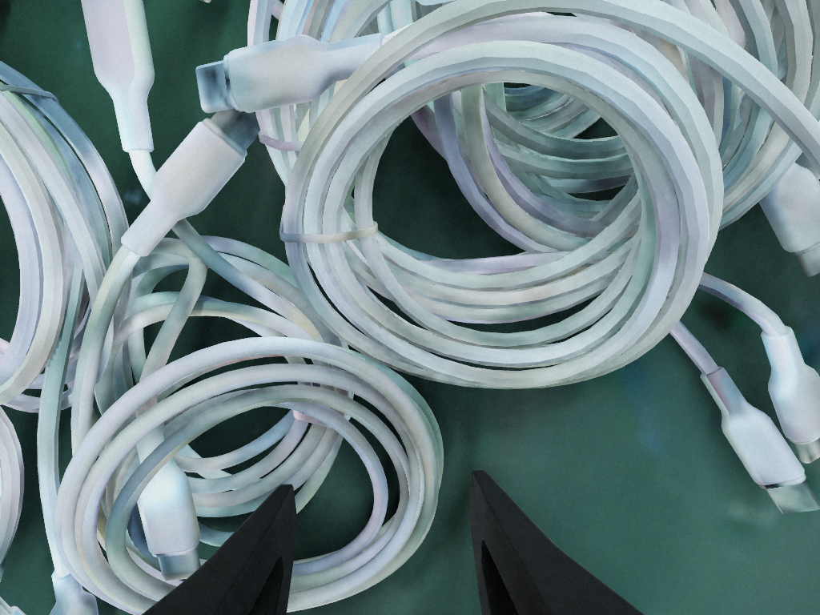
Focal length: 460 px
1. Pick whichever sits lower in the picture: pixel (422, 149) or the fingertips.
In the picture, the fingertips appear lower than pixel (422, 149).
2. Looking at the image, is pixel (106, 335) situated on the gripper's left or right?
Left, judging by the image.
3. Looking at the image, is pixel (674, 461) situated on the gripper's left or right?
Right, judging by the image.
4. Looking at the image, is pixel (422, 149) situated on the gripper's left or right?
Right, judging by the image.
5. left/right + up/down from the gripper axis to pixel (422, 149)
Shift 1.1 cm right and 7.5 cm up.
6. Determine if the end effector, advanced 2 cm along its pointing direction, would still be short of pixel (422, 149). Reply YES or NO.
YES
